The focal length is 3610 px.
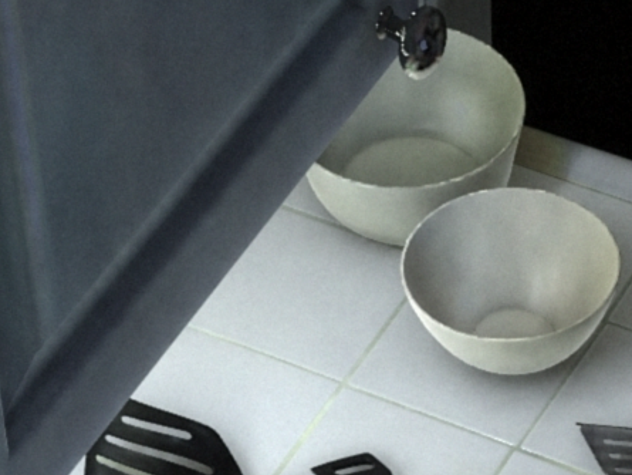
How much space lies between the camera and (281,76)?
1.466 metres

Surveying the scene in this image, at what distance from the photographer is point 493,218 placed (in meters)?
2.098

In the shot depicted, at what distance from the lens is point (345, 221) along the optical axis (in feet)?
7.019

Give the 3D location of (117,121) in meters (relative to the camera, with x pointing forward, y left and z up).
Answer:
(1.329, 0.073, 0.043)

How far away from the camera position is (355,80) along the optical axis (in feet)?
4.979

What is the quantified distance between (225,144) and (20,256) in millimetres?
160

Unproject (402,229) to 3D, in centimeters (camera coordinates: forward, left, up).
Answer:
(212.3, -5.1, 0.5)

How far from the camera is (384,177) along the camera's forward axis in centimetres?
218.9

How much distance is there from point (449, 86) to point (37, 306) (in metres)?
0.909

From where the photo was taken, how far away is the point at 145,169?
4.473 ft

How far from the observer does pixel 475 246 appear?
6.895 feet

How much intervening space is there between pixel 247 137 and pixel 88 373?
0.429 ft

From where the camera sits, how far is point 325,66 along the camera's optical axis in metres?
1.484

